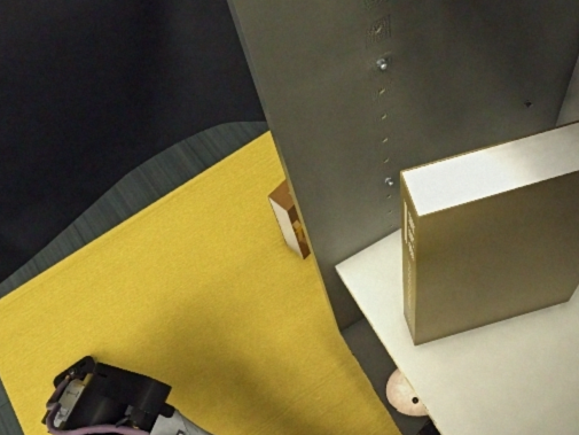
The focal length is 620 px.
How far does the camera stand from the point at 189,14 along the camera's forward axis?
156.0 cm

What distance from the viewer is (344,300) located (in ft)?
2.514

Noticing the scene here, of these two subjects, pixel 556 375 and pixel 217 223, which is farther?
pixel 217 223

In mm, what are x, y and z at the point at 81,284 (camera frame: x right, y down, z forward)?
(-359, 116, 1111)

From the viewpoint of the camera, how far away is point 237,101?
2054 millimetres

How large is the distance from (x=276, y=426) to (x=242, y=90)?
127.0cm

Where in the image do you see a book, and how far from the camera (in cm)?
(480, 254), 46.1 cm

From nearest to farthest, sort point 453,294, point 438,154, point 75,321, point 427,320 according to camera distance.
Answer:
1. point 453,294
2. point 427,320
3. point 438,154
4. point 75,321

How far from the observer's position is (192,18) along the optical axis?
1583mm

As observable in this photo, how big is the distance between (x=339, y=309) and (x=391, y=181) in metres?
0.250

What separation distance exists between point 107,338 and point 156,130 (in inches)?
44.47

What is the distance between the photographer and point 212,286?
3.492 feet

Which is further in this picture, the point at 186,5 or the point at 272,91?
the point at 186,5

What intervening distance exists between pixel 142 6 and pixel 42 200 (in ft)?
2.418

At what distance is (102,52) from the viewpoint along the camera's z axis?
5.289 feet

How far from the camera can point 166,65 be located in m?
1.790

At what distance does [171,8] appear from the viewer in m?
1.529

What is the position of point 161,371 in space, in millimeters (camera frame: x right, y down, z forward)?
(-203, 245, 1007)
